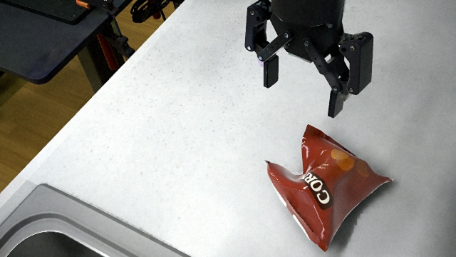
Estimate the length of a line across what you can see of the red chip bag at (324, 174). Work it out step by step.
Real size ~ 10.9 cm
Edges: (289, 211), (348, 150)
Apparent size = sqrt((348 - 289)**2 + (211 - 150)**2) = 85 px
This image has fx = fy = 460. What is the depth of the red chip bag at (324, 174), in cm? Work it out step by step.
Distance from the camera = focal length * real size / apparent size = 460 * 10.9 / 85 = 59.0 cm
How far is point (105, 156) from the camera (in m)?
0.691
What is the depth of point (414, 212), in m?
0.591
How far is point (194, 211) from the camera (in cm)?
62.0
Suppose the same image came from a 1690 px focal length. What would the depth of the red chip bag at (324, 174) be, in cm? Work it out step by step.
Distance from the camera = focal length * real size / apparent size = 1690 * 10.9 / 85 = 216.7 cm
